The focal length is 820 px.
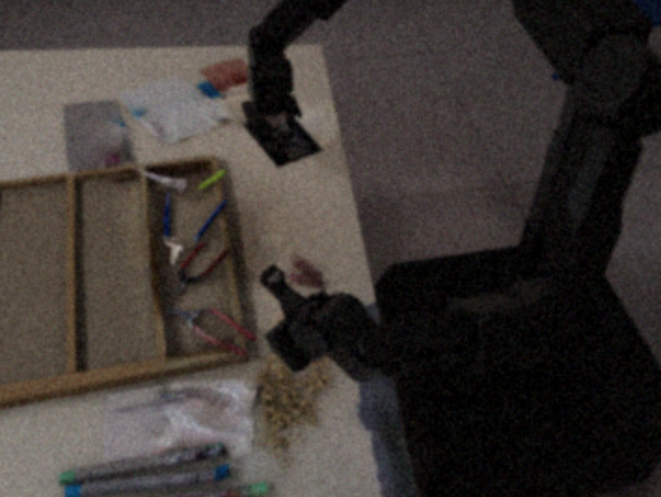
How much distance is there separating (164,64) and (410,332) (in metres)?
1.07

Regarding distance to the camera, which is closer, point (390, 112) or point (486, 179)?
point (486, 179)

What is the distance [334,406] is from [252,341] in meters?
0.18

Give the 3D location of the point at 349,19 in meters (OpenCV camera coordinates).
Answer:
(0.076, -0.955, 3.372)

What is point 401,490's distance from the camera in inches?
46.82

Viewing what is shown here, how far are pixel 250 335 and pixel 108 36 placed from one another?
2.21m

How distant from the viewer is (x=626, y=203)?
8.750 ft

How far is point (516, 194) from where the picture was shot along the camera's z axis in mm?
2672

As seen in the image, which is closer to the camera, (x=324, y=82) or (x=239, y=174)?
(x=239, y=174)

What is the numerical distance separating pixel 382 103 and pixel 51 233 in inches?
67.40

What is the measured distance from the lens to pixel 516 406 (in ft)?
6.02

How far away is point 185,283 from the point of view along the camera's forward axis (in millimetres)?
1411

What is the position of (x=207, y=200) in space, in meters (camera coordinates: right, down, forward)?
(-0.228, -0.092, 1.564)

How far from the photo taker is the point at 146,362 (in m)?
1.30

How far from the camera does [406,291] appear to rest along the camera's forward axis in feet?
6.72

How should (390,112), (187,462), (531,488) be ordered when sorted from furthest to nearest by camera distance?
(390,112)
(531,488)
(187,462)

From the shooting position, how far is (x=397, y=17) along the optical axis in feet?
11.18
